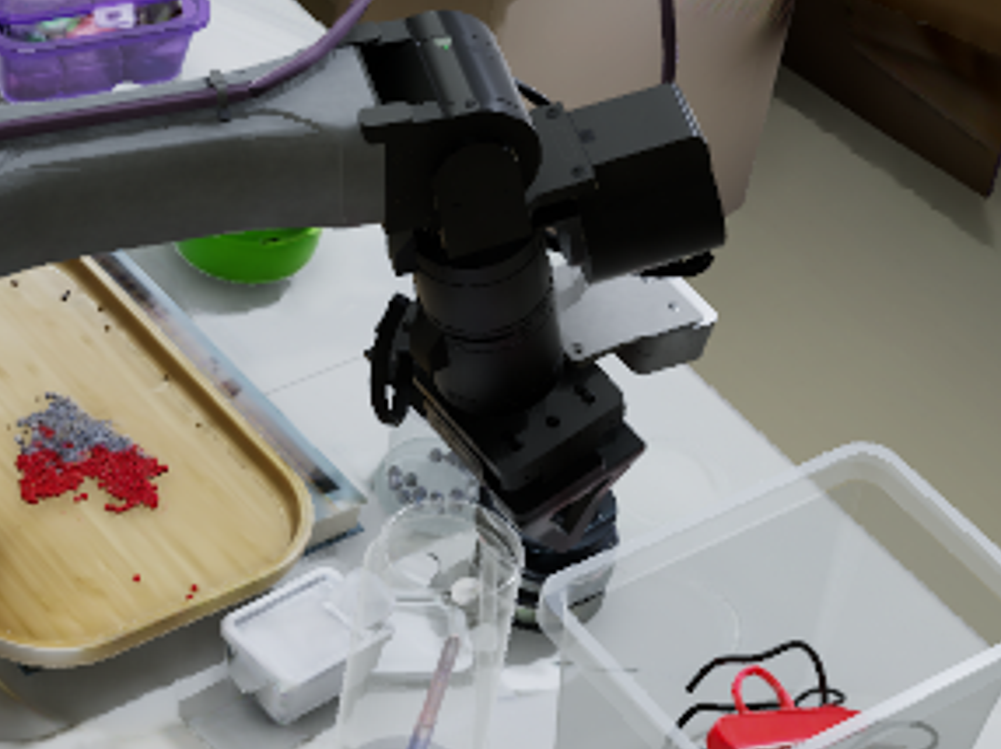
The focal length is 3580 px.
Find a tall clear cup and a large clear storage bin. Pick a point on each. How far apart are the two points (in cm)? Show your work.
Tall clear cup: at (442, 656), depth: about 168.6 cm
Large clear storage bin: at (638, 659), depth: about 178.8 cm
Difference in the image plane: about 9.8 cm
Depth difference = 178.8 - 168.6 = 10.2 cm
Distance = sqrt(difference in the image plane^2 + depth difference^2) = sqrt(9.8^2 + 10.2^2) = 14.1 cm
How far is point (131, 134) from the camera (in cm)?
137.1
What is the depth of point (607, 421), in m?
1.520
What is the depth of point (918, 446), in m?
3.205
